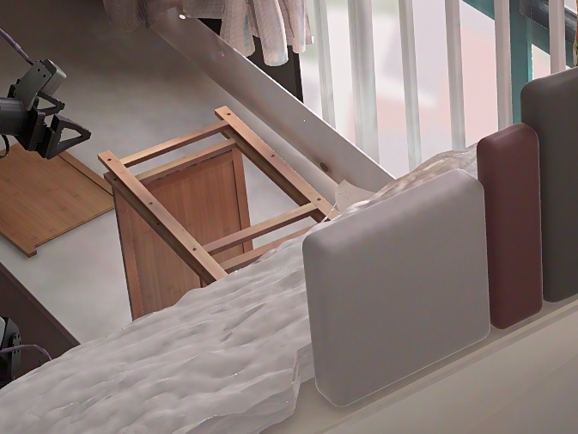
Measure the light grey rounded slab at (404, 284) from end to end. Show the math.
True size ≈ 23.9 cm
Edges: (310, 327), (486, 248)
Apparent size = sqrt((486 - 310)^2 + (327 - 248)^2) = 193 px
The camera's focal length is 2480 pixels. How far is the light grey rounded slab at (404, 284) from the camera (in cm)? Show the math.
Depth = focal length * true size / apparent size = 2480 * 23.9 / 193 = 307.1 cm
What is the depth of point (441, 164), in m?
3.334
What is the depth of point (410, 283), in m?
2.952
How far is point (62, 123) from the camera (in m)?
3.734
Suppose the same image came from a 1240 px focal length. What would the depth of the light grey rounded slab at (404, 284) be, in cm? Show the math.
Depth = focal length * true size / apparent size = 1240 * 23.9 / 193 = 153.6 cm
